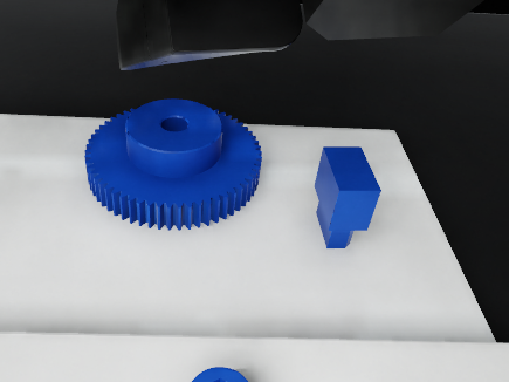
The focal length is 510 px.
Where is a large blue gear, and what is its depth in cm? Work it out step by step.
Position in the image: (158, 166)
Opposite edges: (86, 174), (262, 154)
Size in pixels = sqrt((262 - 86)^2 + (174 - 154)^2) = 177 px
True size ≈ 6.1 cm
Depth = focal length * true size / size in pixels = 510 * 6.1 / 177 = 17.6 cm
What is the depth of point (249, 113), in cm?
23.3
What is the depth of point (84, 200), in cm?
17.3
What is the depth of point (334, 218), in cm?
15.1
